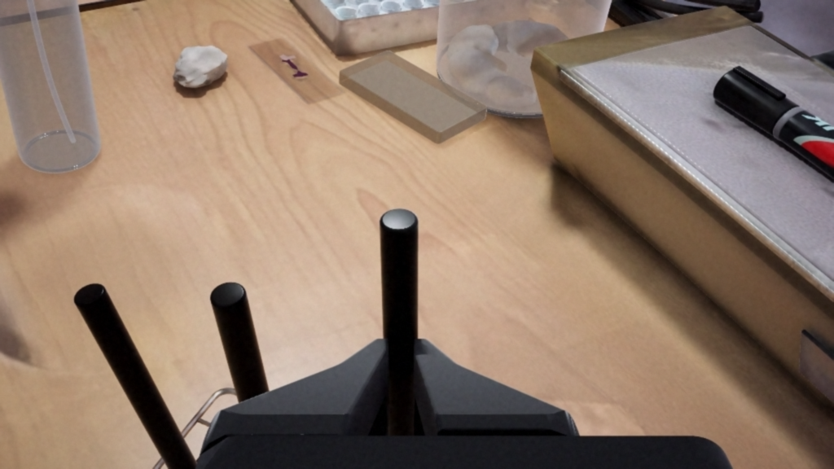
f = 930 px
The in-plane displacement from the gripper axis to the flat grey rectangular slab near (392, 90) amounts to 0.01 meters left and 0.03 meters down.
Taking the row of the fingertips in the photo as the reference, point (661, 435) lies below it.
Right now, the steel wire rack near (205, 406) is 0.12 meters from the gripper tips.
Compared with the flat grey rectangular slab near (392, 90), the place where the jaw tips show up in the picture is lower.
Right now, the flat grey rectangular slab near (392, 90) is 0.36 meters from the gripper tips.
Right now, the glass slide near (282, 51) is 0.42 meters from the gripper tips.
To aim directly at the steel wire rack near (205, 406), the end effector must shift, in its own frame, down.
